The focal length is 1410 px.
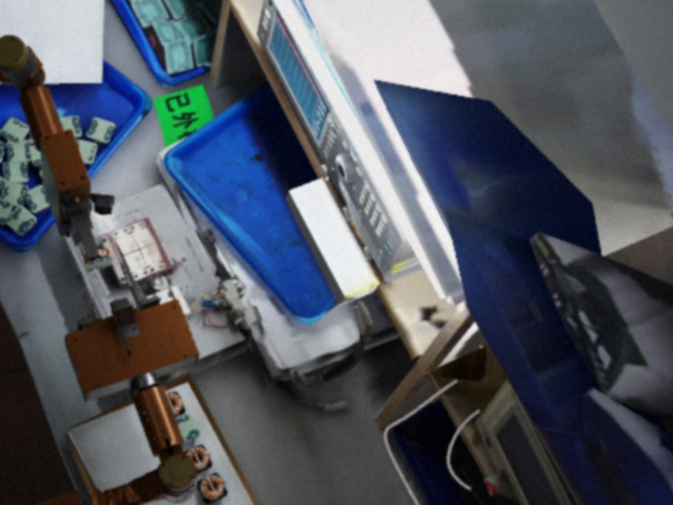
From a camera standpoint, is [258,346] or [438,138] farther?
[258,346]

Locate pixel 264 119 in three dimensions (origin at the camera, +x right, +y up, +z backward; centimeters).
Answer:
(-11.1, 20.5, -217.1)

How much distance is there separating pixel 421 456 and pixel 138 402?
0.469 metres

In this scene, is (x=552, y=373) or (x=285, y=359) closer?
(x=552, y=373)

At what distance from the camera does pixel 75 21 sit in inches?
86.61

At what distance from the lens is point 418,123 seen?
5.442 ft

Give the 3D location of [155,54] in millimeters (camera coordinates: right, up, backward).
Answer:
(-287, 315, -2244)

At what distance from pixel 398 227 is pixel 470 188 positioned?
150 millimetres

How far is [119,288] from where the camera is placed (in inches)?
80.00

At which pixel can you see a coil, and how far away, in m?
(215, 488), 1.943 m

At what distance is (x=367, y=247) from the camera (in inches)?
71.08

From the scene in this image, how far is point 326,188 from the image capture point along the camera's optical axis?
6.035ft

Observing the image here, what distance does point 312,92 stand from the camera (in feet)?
6.009

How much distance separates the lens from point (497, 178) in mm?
1619

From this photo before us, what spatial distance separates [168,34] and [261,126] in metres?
0.219

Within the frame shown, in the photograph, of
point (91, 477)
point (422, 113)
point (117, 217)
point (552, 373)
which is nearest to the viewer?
point (552, 373)

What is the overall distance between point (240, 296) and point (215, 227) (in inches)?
4.79

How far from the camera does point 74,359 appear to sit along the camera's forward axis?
1.813m

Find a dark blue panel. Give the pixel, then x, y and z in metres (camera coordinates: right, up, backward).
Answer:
(466, 179), at (0.148, 0.083, -1.610)
